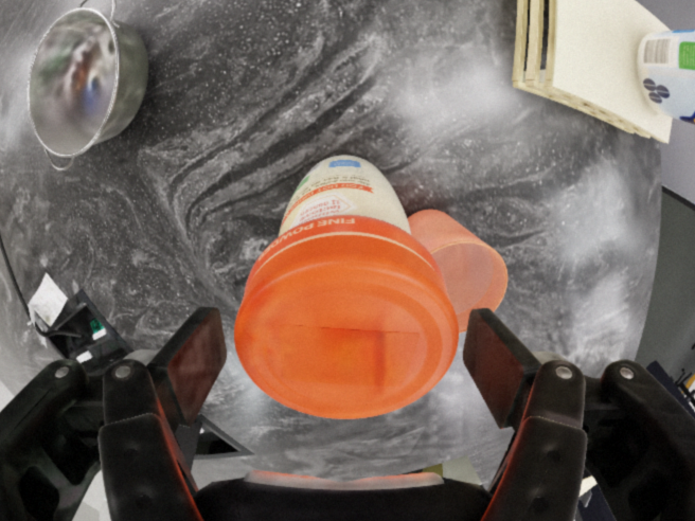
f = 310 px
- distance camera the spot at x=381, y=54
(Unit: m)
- 0.188 m
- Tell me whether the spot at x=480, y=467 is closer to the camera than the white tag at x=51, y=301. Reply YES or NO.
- NO
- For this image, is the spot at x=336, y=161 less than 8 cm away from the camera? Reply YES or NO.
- NO
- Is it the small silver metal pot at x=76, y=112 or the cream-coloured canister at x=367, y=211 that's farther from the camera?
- the small silver metal pot
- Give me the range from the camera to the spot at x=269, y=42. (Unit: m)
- 0.182 m
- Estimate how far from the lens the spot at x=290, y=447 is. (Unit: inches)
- 17.2 in
